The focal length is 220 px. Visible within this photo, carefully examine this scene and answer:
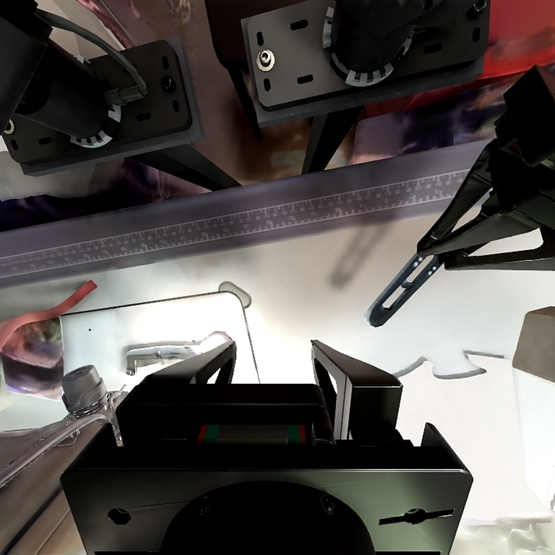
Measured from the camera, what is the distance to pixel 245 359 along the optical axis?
0.286m

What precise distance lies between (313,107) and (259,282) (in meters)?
0.188

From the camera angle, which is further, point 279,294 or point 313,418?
point 279,294

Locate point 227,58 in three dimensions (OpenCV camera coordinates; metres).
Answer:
(-0.104, -0.463, 0.454)

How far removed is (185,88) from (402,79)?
0.206 m

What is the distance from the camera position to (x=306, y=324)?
0.881 ft

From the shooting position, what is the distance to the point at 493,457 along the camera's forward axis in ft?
0.961

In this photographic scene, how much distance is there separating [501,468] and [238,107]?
1.195 m

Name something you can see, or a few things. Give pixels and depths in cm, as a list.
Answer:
- grey knob [84, 375]: 15.6 cm

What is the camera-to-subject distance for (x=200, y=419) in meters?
0.063

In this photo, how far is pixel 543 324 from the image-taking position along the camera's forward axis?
3.32 inches

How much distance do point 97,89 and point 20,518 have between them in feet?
0.980

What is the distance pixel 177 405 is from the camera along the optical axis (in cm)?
6.8

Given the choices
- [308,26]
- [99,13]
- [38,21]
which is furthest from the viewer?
[99,13]

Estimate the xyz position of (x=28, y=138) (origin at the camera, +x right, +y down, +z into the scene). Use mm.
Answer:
(-258, -144, 223)

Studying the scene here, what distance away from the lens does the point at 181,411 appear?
0.214 feet

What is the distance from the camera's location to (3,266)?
0.274 m

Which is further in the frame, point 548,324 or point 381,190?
point 381,190
